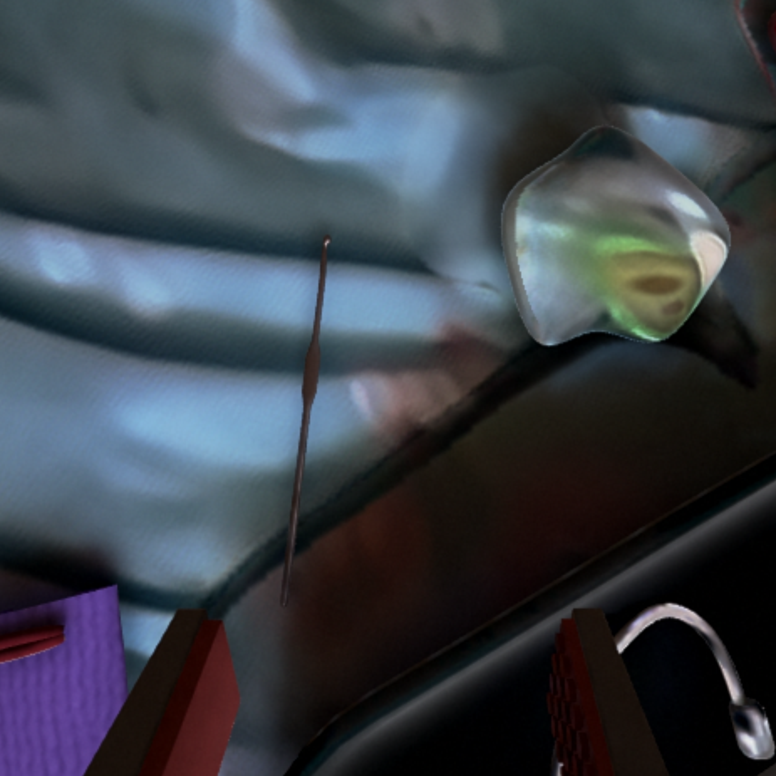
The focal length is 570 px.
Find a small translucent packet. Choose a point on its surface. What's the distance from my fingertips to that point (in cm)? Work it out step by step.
Where the fingertips would meet: pixel (392, 650), depth ≈ 10.0 cm
Small translucent packet: pixel (575, 217), depth ≈ 21.0 cm
Forward = object depth - fingertip depth = 21.0 - 10.0 = 11.0 cm
Right of the fingertips ≈ 5.9 cm
Down from the fingertips ≈ -9.9 cm
Distance = √(forward² + right² + down²) = √(11.0² + 5.9² + (-9.9)²) = 15.9 cm
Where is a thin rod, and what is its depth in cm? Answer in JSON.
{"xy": [309, 386], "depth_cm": 21.7}
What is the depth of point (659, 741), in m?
0.18
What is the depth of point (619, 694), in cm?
8.2
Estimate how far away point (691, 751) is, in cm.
18.4
